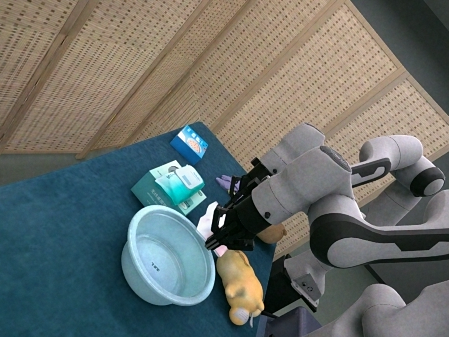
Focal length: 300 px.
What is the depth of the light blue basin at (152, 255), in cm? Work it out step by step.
Real size ≈ 23.7 cm
Edge pixels: (167, 304), (170, 208)
Size in the image = √((170 − 167)² + (304 − 208)²) = 96 px
Distance = focal length × real size ÷ size in the image = 300 × 23.7 ÷ 96 = 74.1 cm
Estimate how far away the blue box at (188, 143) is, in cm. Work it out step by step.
Real size ≈ 13.9 cm
Edge pixels: (178, 133), (202, 156)
Size in the image = √((202 − 178)² + (156 − 133)²) = 33 px
Distance = focal length × real size ÷ size in the image = 300 × 13.9 ÷ 33 = 126.4 cm
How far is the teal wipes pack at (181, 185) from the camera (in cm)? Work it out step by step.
Real size ≈ 9.2 cm
Edge pixels: (171, 172), (190, 196)
Size in the image = √((190 − 171)² + (196 − 172)²) = 31 px
Distance = focal length × real size ÷ size in the image = 300 × 9.2 ÷ 31 = 89.0 cm
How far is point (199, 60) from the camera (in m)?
1.857
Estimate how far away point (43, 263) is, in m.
0.562
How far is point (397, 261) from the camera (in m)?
0.494
